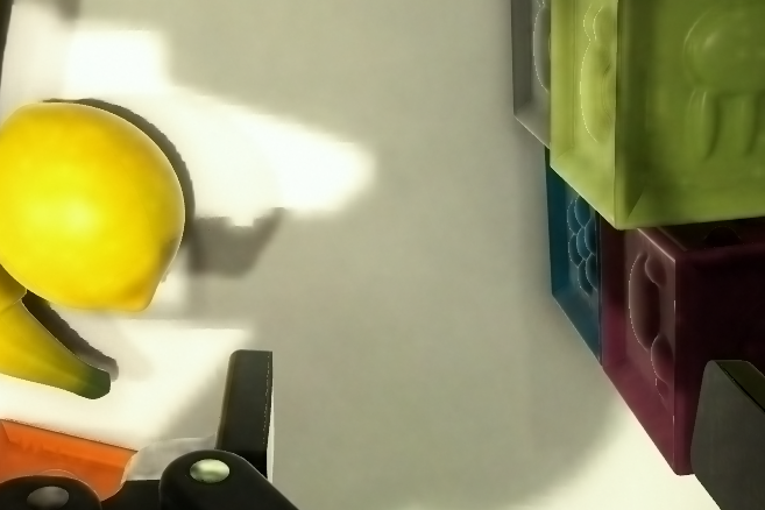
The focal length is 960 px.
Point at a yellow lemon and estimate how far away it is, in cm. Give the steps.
Location: (89, 246)
Edge pixels: (34, 293), (122, 118)
Apparent size = √((122 − 34)² + (293 − 118)²) = 196 px
Physical size ≈ 5.3 cm
Distance from the camera = focal length × physical size ÷ apparent size = 960 × 5.3 ÷ 196 = 26.0 cm
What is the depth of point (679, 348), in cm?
20.4
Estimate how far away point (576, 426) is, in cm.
33.3
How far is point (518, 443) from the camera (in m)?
0.335
